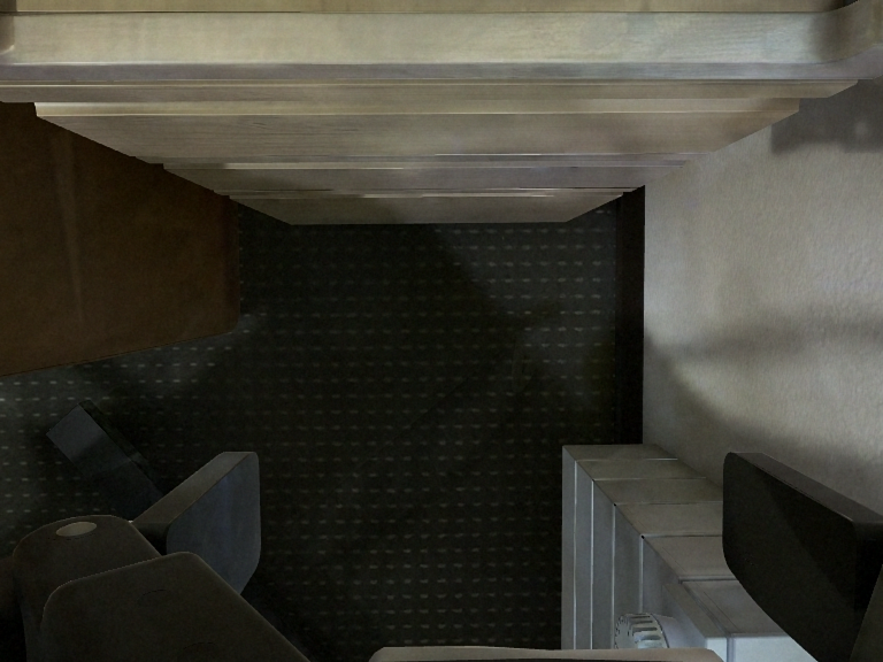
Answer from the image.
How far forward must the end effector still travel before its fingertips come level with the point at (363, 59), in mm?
115 millimeters
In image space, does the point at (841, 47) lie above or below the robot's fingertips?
above
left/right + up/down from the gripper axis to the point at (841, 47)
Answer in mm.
144 millimeters right / 134 millimeters up
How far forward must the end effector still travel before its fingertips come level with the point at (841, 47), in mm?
114 millimeters
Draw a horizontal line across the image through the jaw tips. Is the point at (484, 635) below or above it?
below
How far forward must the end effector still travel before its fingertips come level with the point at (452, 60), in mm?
115 millimeters
